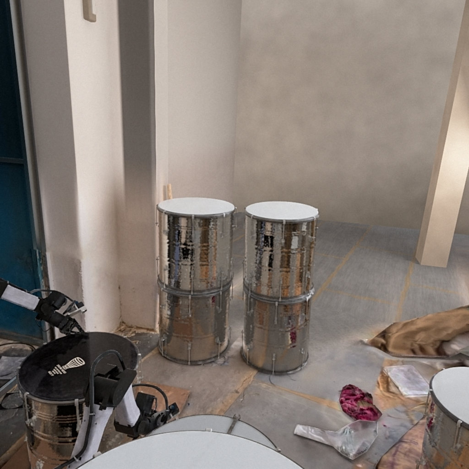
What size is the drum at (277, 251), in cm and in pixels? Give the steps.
Real span ≈ 56.3 cm
Opposite edges: (274, 300), (282, 201)
Span in the image = sqrt((282 - 274)^2 + (300 - 201)^2) = 99 px
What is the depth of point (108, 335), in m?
1.67
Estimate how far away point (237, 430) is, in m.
1.19
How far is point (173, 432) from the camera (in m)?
0.62
